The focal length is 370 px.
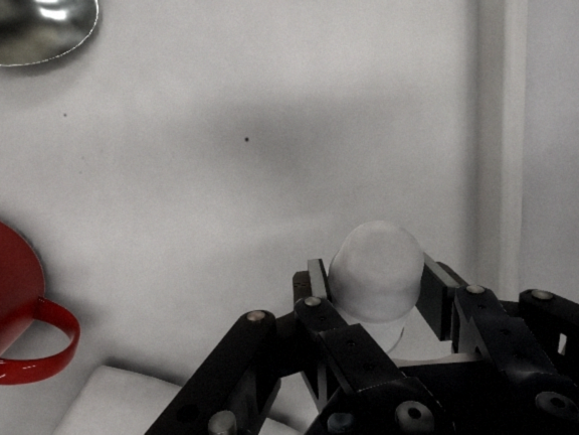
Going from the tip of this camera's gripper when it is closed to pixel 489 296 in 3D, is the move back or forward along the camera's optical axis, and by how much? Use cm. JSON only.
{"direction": "back", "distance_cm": 5.0}

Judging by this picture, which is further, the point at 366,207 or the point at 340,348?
the point at 366,207

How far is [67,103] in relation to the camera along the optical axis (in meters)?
0.185

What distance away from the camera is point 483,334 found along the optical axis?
0.302 feet

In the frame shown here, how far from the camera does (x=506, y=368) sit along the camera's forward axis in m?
0.080

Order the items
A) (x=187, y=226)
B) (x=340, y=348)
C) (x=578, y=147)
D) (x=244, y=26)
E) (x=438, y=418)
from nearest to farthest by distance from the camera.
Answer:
(x=438, y=418), (x=340, y=348), (x=244, y=26), (x=187, y=226), (x=578, y=147)

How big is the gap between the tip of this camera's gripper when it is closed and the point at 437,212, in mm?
94

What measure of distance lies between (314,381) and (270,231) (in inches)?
4.48

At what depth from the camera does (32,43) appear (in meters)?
0.166

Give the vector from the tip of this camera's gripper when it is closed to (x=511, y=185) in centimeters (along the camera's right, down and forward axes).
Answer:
(9.0, -4.4, 3.8)

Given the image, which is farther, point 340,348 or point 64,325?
point 64,325

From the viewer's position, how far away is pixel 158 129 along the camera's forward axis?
195mm

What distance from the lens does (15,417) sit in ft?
0.745

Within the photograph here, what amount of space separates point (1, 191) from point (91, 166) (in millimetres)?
46

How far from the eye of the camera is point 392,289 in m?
0.125

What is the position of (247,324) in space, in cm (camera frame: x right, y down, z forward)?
(-1.3, 3.2, 11.2)

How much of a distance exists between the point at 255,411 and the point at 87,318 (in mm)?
156

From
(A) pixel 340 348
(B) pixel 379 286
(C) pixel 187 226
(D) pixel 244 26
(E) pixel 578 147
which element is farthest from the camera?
(E) pixel 578 147

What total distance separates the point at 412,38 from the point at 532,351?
0.574 ft

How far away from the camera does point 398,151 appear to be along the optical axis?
0.219 meters

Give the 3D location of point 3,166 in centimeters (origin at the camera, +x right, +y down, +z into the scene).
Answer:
(-14.4, -2.6, 18.9)

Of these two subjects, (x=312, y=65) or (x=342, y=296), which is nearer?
(x=342, y=296)

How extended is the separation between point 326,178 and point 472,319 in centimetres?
13.0

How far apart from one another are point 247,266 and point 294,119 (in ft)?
0.294

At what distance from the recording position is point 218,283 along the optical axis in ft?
0.733

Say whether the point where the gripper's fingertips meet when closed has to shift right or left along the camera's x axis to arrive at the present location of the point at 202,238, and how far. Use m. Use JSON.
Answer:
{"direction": "left", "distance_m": 0.084}

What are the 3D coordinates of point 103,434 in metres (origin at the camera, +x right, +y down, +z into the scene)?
(-0.102, 0.119, 0.206)
